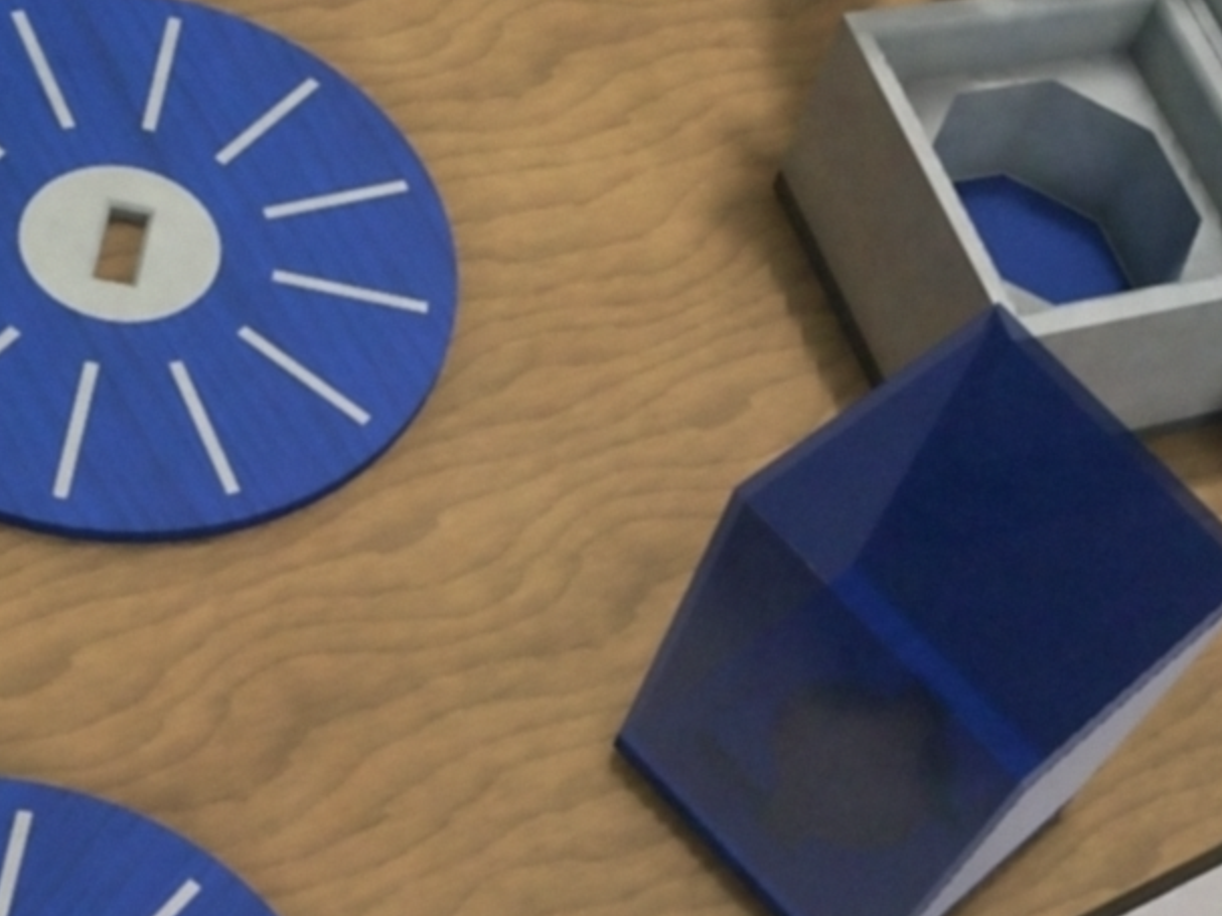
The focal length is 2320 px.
need width of the translucent blue container near [898, 699] around 0.094 m
Along the viewing direction, how far away is the translucent blue container near [898, 699]? around 0.308 m
